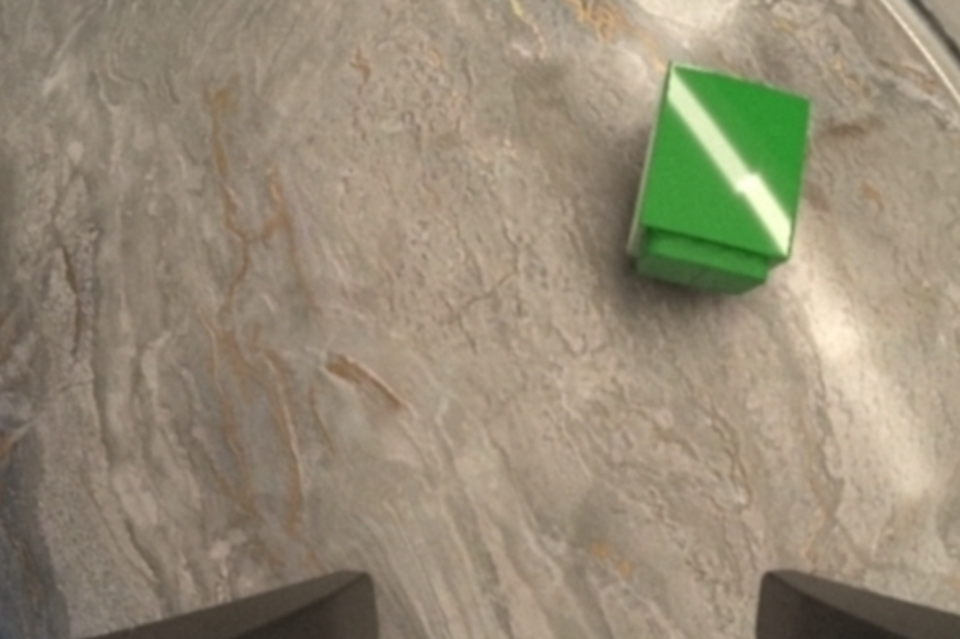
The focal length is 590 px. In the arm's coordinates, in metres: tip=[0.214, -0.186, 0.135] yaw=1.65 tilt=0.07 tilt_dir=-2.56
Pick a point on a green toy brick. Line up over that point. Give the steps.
Green toy brick: at (713, 179)
Spot straight below the gripper: (576, 495)
Error right in the image ≈ 0.029 m
Error up in the image ≈ 0.070 m
Image right, in the arm's axes = (cos(yaw), sin(yaw)) = (cos(1.65), sin(1.65)) = (-0.079, 0.997)
Image up, in the arm's axes = (-sin(yaw), cos(yaw)) = (-0.997, -0.079)
Move = error right · image right + error up · image up = 0.029 · (-0.079, 0.997) + 0.070 · (-0.997, -0.079) = (-0.072, 0.023) m
Goal = tip + move = (0.214, -0.186) + (-0.072, 0.023) = (0.142, -0.163) m
Length of the move = √((-0.072)² + 0.023²) = 0.076 m
Lined up to begin with (within 0.02 m)? 0.076 ≥ 0.02, so no
